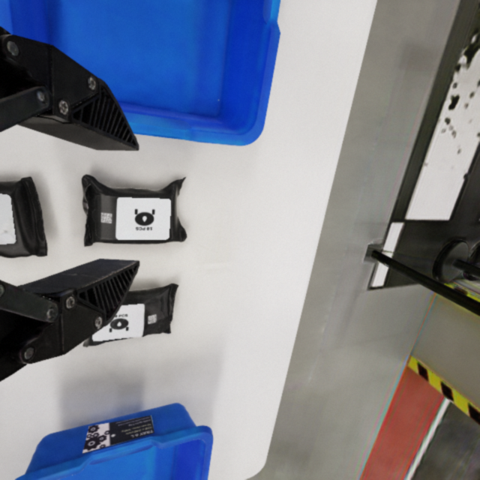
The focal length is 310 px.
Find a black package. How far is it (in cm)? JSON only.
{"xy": [121, 217], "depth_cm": 36.0}
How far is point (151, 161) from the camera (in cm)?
38.2
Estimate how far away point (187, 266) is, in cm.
45.7
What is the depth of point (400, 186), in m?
1.648
